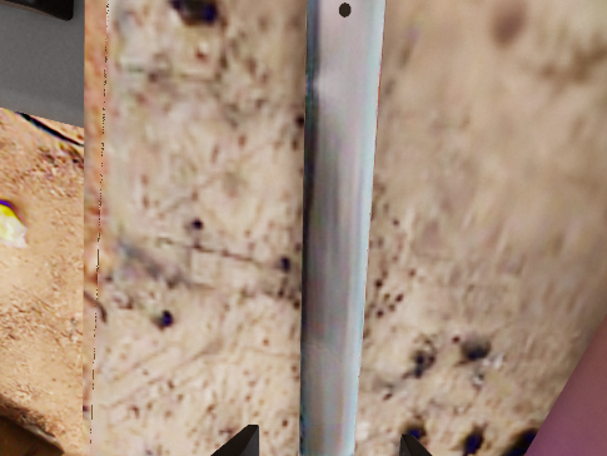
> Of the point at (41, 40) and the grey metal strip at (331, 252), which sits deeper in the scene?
point at (41, 40)
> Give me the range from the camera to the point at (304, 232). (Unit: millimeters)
108
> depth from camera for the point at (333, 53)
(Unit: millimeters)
95
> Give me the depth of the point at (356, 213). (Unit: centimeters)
10.3
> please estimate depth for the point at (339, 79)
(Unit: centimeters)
9.6
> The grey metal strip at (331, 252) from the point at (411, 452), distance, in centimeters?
5.2
